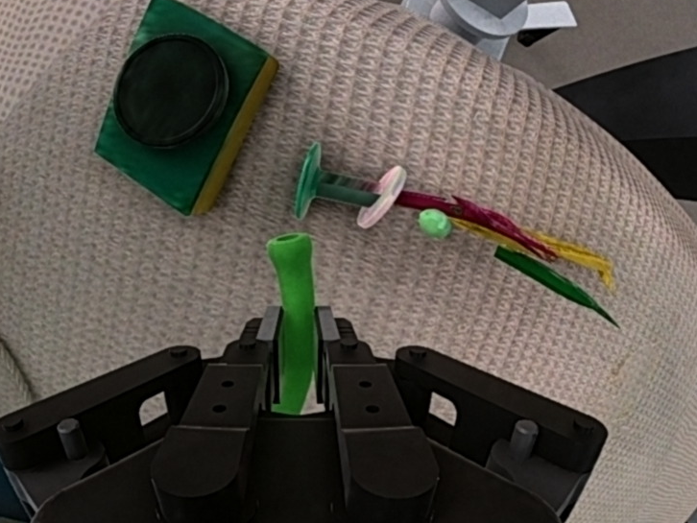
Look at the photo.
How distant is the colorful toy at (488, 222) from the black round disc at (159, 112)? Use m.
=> About 0.162 m.
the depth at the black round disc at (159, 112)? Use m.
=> About 0.152 m.
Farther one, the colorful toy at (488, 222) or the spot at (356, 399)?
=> The colorful toy at (488, 222).
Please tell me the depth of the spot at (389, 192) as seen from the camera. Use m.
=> About 0.167 m.
